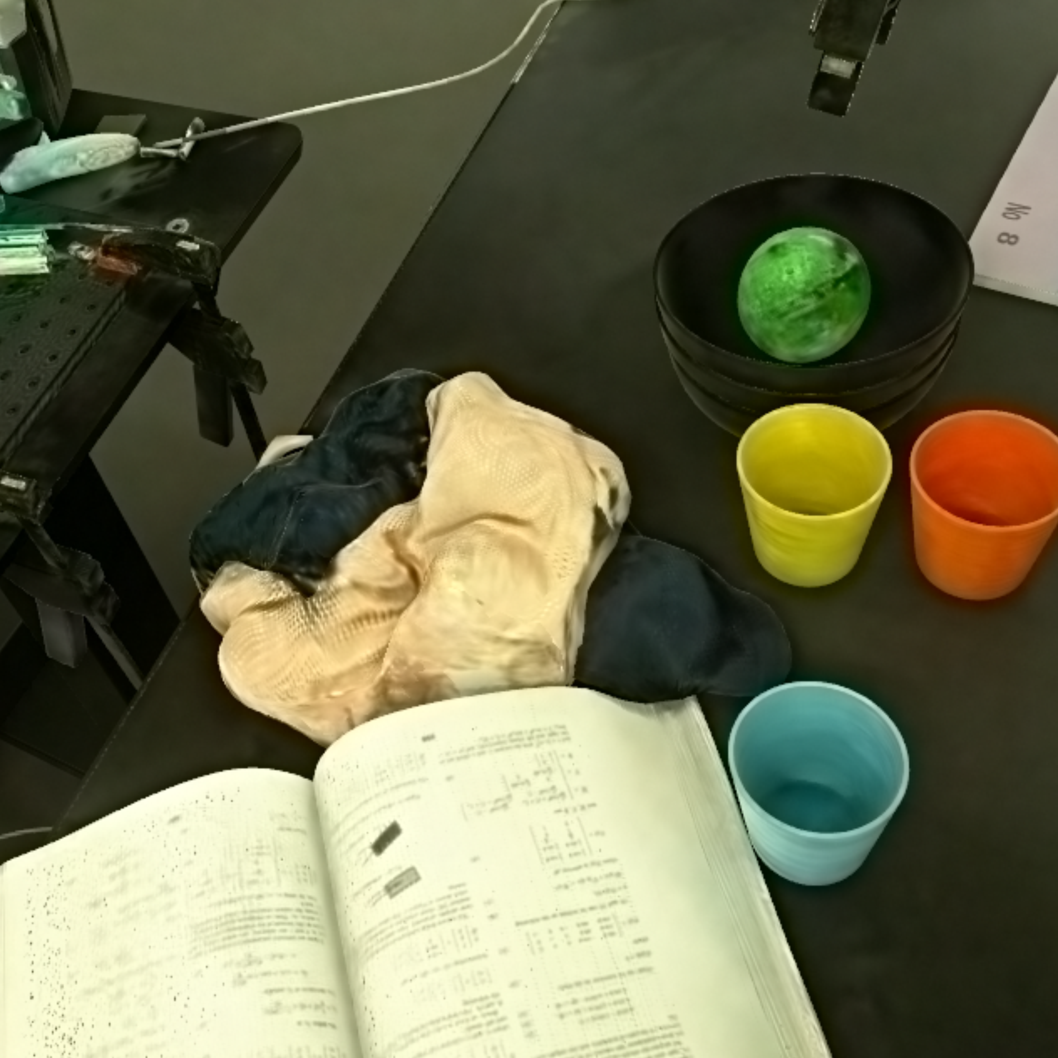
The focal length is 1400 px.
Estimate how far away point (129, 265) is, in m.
1.00
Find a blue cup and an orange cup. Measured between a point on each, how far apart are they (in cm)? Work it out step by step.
Blue cup: pixel (821, 765), depth ≈ 69.6 cm
Orange cup: pixel (986, 511), depth ≈ 77.6 cm
Offset across the image ≈ 17.1 cm
Depth offset = 77.6 − 69.6 = 8.0 cm
Straight-line distance = √(offset across the image² + depth offset²) = √(17.1² + 8.0²) = 18.9 cm
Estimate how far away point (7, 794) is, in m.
1.65
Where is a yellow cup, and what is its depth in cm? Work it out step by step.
Position in the image: (816, 494)
Opposite edges: (769, 572), (836, 407)
Size in the image = √((836 − 769)² + (572 − 407)²) = 178 px
True size ≈ 9.9 cm
Distance from the camera = focal length × true size / size in the image = 1400 × 9.9 / 178 = 77.9 cm
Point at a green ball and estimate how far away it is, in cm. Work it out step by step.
Position in the image: (811, 315)
Opposite edges: (804, 228), (804, 362)
Size in the image = 362 − 228 = 134 px
True size ≈ 7.7 cm
Distance from the camera = focal length × true size / size in the image = 1400 × 7.7 / 134 = 80.4 cm
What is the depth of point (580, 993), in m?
0.62
